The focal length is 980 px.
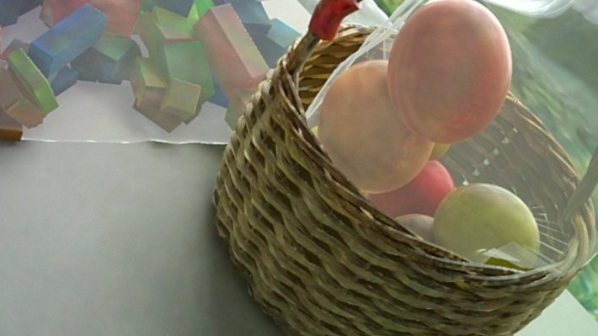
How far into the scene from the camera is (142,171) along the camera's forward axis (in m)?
0.611

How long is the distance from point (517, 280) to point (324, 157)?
119 millimetres

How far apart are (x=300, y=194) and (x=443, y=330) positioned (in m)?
0.105

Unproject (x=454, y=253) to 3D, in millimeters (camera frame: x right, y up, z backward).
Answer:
(80, -44, -507)

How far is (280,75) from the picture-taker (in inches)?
22.38

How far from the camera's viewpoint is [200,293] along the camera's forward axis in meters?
0.560

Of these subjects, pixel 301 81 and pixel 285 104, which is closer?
pixel 285 104

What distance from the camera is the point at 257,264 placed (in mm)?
560

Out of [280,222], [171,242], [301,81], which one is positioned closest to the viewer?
[280,222]

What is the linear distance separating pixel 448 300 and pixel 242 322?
0.392 feet

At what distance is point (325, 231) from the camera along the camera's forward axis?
0.525 meters

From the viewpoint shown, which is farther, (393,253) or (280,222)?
(280,222)

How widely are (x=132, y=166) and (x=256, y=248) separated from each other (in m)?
0.105

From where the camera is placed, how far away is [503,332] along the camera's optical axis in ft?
1.772

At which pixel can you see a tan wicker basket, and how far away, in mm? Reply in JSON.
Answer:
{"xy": [302, 253], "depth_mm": 536}

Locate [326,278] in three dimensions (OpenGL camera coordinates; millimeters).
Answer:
(15, -59, -529)

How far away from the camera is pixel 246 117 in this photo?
22.83 inches

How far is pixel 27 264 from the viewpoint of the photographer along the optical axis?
52.6cm
